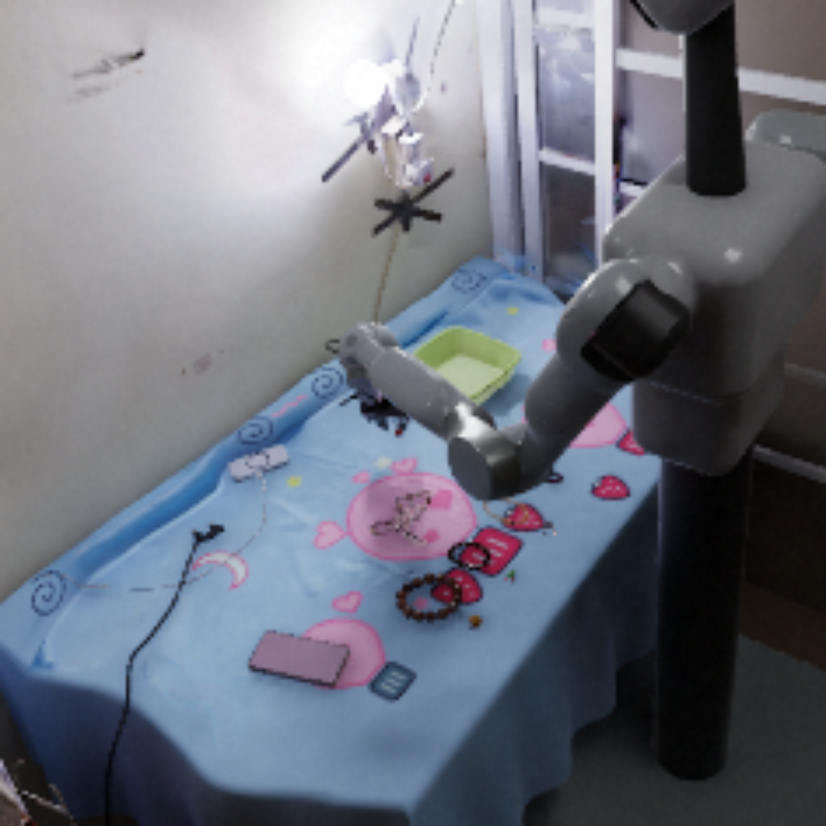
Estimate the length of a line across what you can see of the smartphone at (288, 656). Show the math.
Real size ≈ 14.1 cm
Opposite edges: (255, 650), (345, 668)
Size in pixels = √((345 - 255)² + (668 - 650)²) = 92 px
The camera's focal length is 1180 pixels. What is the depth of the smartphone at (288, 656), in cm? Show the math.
Distance = focal length · real size / size in pixels = 1180 · 14.1 / 92 = 180.8 cm
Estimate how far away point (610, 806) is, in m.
1.993
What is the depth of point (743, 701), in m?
2.139
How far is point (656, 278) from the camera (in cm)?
131.7
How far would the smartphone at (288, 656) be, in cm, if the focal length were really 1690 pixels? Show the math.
Distance = focal length · real size / size in pixels = 1690 · 14.1 / 92 = 259.0 cm
